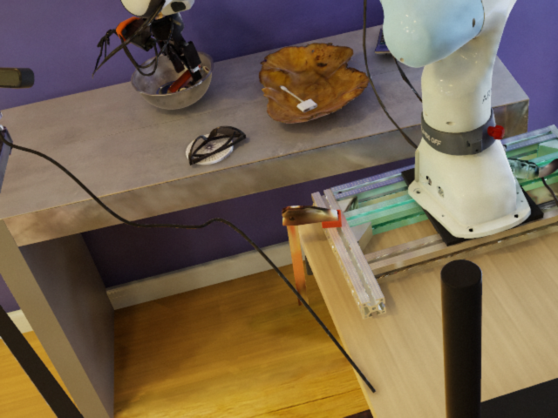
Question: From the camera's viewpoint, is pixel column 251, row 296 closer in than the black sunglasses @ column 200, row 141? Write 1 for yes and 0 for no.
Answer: 0

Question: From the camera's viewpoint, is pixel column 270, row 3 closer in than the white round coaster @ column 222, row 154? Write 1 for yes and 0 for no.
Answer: 0

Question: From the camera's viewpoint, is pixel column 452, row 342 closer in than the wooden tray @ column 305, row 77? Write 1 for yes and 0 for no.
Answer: 1

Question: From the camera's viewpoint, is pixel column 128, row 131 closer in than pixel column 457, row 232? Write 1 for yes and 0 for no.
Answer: 0

